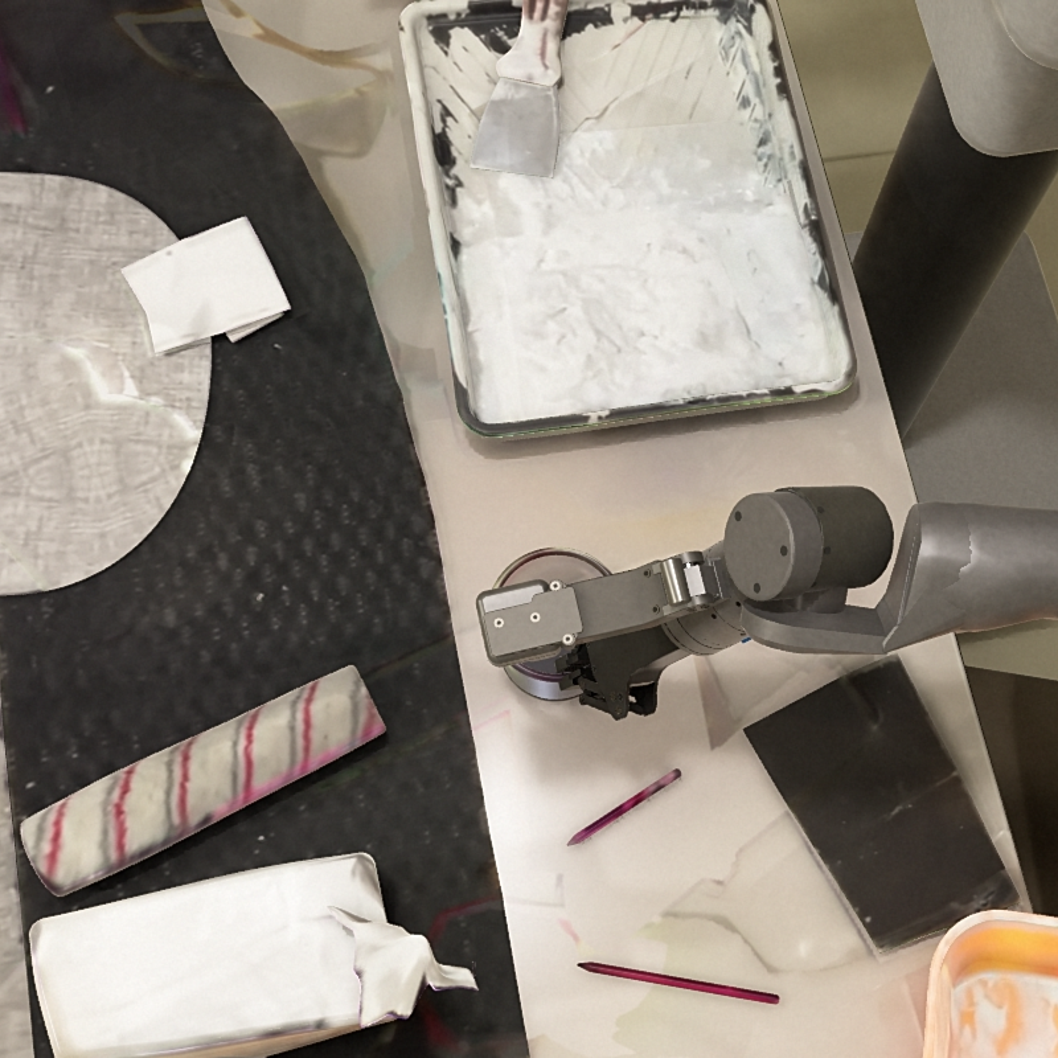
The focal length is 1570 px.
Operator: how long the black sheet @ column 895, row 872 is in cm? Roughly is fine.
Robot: 19 centimetres.
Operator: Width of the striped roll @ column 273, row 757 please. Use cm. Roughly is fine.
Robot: 6 centimetres.
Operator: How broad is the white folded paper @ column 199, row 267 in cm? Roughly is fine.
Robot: 10 centimetres.
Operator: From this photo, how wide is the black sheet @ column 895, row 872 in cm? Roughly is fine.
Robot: 12 centimetres.
